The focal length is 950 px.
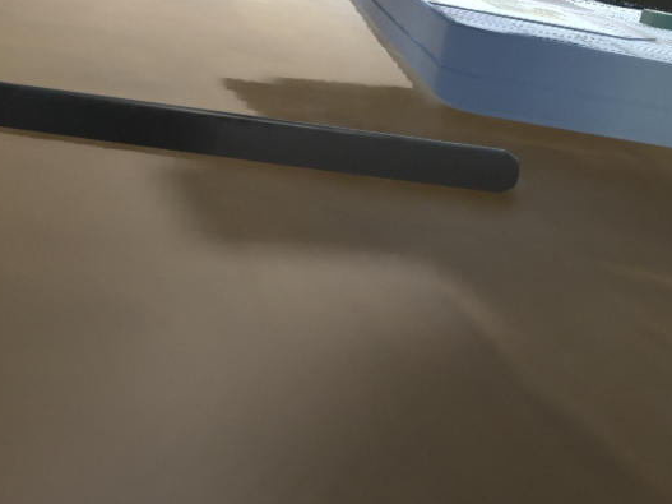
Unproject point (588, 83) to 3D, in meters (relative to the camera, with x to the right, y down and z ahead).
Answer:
(0.056, -0.037, 0.214)

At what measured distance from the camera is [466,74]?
21.4 centimetres

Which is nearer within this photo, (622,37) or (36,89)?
(36,89)

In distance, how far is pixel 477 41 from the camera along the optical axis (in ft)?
0.691

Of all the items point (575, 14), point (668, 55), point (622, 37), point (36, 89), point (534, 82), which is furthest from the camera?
point (575, 14)

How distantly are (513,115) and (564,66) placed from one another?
1.5 cm

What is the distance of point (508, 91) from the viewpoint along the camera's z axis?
8.40 inches

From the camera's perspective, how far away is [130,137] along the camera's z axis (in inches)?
5.54

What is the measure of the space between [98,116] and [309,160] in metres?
0.032

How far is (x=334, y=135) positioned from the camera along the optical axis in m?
0.146

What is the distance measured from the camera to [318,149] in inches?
5.72

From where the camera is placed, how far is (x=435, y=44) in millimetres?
228

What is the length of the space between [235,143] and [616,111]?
0.354 ft

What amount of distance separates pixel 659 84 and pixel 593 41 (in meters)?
0.052

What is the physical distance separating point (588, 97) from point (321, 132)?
9.2cm

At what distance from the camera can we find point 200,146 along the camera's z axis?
143 millimetres

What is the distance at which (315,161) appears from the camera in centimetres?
14.6

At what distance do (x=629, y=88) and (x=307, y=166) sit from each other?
0.100 metres

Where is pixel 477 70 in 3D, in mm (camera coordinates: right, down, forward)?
(31, -40, 212)

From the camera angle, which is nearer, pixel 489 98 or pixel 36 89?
pixel 36 89

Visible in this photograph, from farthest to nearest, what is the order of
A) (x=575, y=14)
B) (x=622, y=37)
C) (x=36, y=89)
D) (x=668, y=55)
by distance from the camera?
1. (x=575, y=14)
2. (x=622, y=37)
3. (x=668, y=55)
4. (x=36, y=89)

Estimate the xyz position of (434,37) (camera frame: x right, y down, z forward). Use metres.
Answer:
(0.024, -0.052, 0.231)

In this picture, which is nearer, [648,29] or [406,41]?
[406,41]
